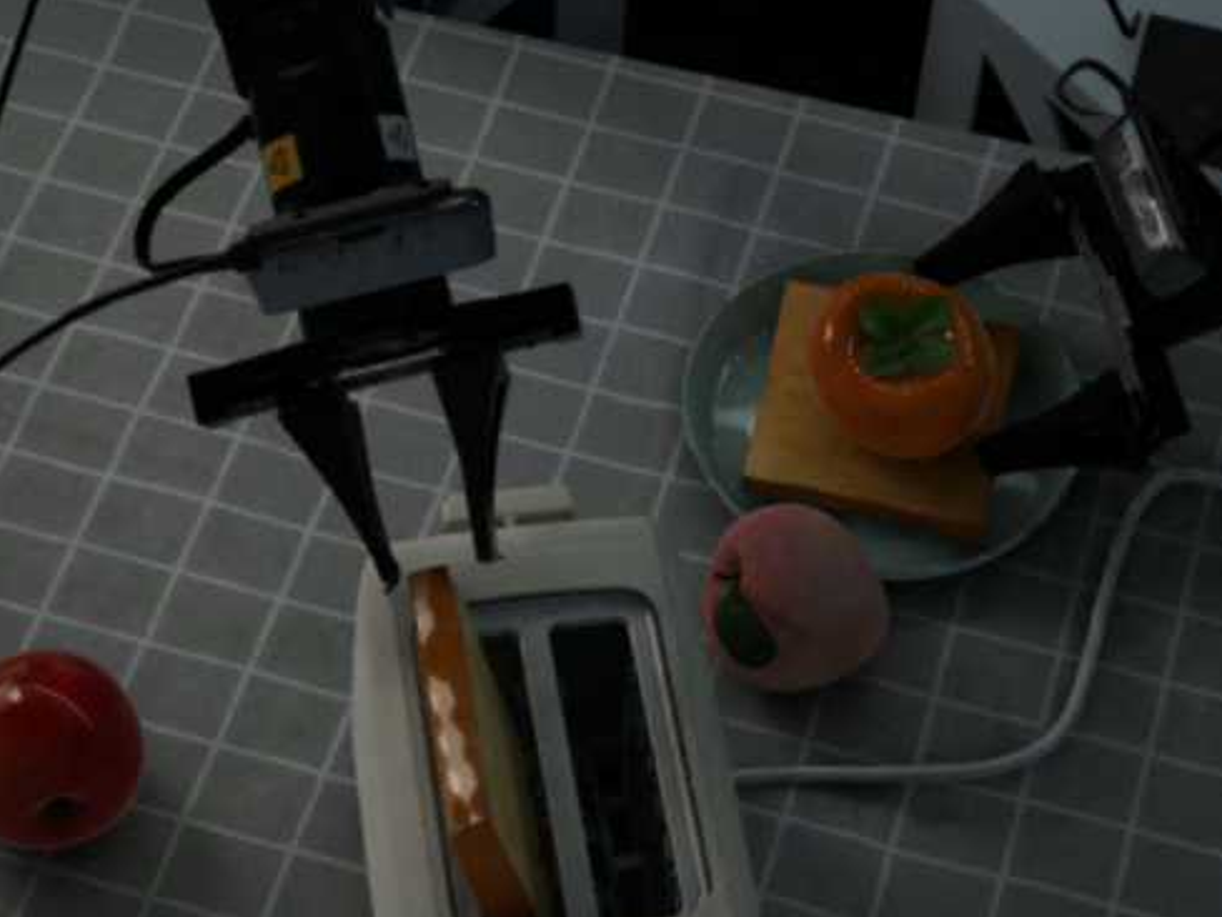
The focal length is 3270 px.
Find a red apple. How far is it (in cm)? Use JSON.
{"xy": [56, 727], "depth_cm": 130.2}
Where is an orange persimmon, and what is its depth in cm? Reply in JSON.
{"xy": [895, 377], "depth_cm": 144.0}
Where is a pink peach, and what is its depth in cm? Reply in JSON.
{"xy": [797, 625], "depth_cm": 137.0}
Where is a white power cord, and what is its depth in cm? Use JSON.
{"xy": [822, 772], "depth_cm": 138.8}
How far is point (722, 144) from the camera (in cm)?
161.1
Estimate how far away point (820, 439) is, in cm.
147.8
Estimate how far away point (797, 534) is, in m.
1.377
